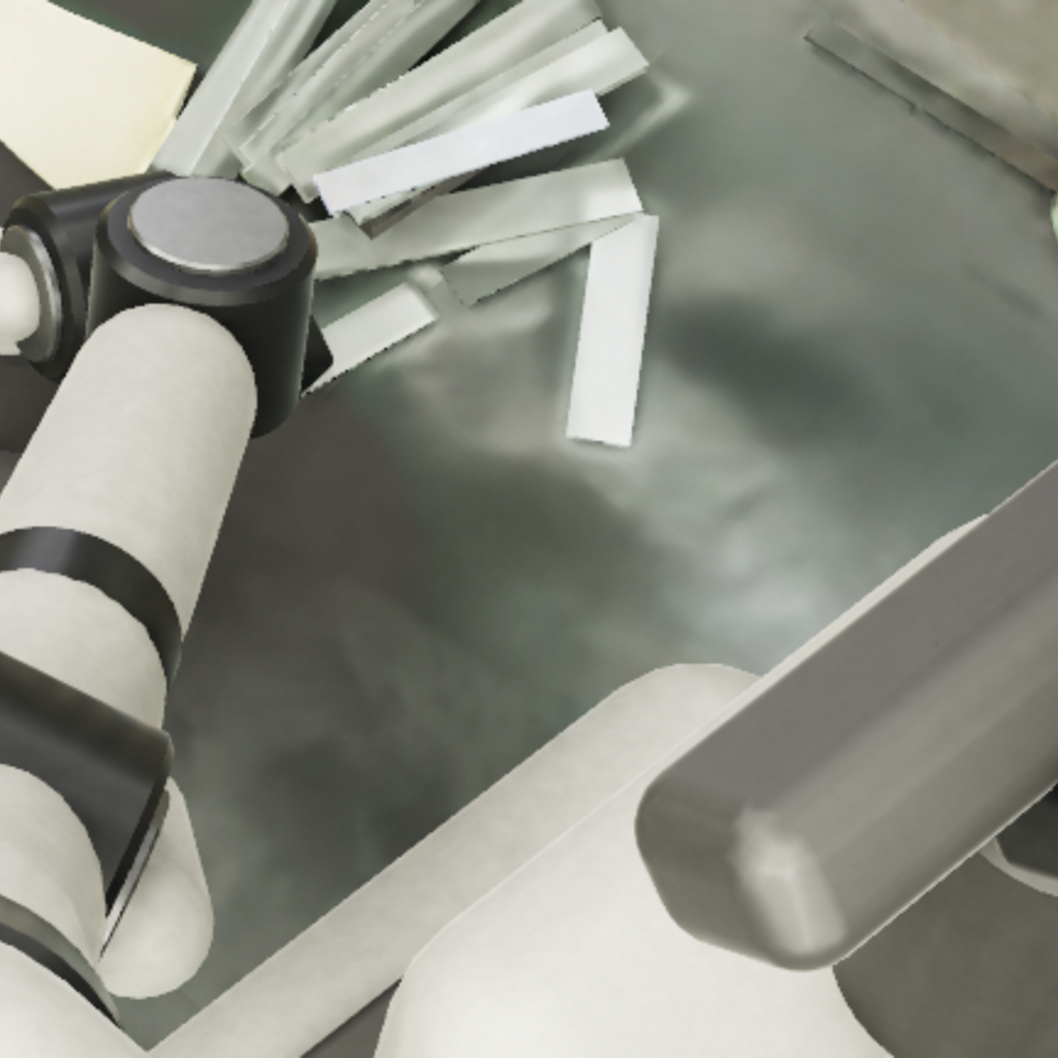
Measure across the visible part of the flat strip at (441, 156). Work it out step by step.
True span: about 10.9 cm
Edge pixels: (320, 195), (599, 107)
Span in pixels = sqrt((599 - 320)^2 + (195 - 107)^2) = 293 px
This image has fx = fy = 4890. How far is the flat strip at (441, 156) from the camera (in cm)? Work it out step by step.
Distance from the camera = focal length * true span / span in pixels = 4890 * 10.9 / 293 = 181.9 cm
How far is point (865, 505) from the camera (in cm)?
170.0
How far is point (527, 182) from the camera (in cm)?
174.5
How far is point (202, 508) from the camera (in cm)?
131.8
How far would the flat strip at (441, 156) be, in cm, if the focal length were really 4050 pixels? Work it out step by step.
Distance from the camera = focal length * true span / span in pixels = 4050 * 10.9 / 293 = 150.7 cm
